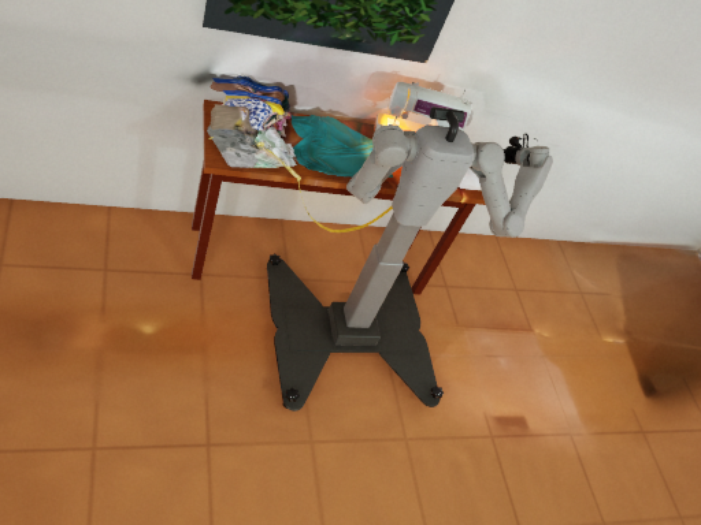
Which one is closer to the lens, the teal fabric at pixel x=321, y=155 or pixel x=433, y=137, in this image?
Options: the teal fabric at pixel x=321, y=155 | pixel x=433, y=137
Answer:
pixel x=433, y=137
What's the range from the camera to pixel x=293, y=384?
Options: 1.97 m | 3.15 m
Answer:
3.15 m
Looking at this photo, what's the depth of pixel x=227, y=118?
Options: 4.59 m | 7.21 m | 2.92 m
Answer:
2.92 m
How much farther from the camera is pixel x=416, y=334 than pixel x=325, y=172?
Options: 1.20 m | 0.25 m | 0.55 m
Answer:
0.55 m
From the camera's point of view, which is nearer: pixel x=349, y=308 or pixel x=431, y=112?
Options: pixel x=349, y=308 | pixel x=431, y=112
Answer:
pixel x=431, y=112
